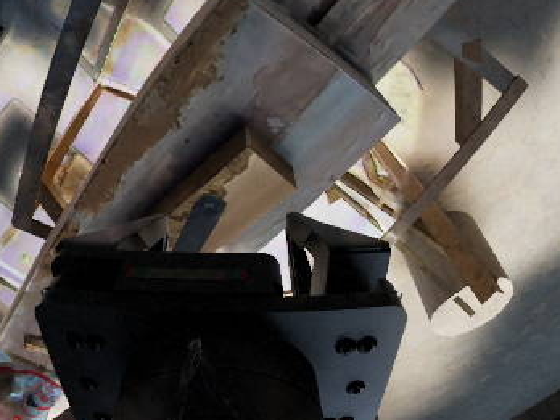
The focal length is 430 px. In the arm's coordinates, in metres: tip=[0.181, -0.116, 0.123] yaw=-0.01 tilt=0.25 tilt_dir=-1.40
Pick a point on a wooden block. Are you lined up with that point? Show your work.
Wooden block: pixel (255, 187)
Going straight down, the gripper lands at: (224, 98)
Offset right in the picture ≈ 0.022 m
Offset up in the picture ≈ -0.062 m
Picture right, in the arm's axes = (cos(yaw), sin(yaw)) = (cos(-0.01), sin(-0.01)) = (1.000, -0.010)
Picture up, in the arm's axes = (-sin(yaw), cos(yaw)) = (0.010, 1.000)
Move = offset right × picture right + offset up × picture up = 0.022 × (1.000, -0.010) + (-0.062) × (0.010, 1.000) = (0.021, -0.062) m
New position = tip + move = (0.181, -0.116) + (0.021, -0.062) = (0.202, -0.178) m
Length of the move = √(0.021² + (-0.062)²) = 0.065 m
Lined up (within 0.02 m)? 0.065 ≥ 0.02, so no
